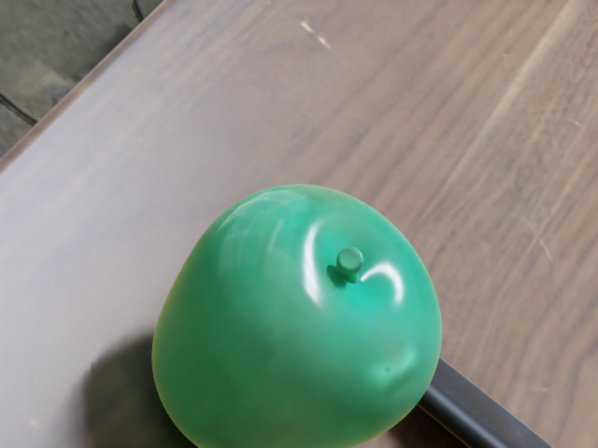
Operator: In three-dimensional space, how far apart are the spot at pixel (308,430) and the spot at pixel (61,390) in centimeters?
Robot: Around 6.9 centimetres, point to point.
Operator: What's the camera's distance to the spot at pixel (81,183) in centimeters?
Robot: Roughly 57.1 centimetres.
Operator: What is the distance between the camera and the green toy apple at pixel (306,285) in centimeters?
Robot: Around 49.6 centimetres.
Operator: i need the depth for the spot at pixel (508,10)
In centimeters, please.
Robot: Approximately 75.4 centimetres.
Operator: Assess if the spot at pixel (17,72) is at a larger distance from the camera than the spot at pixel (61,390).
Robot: yes
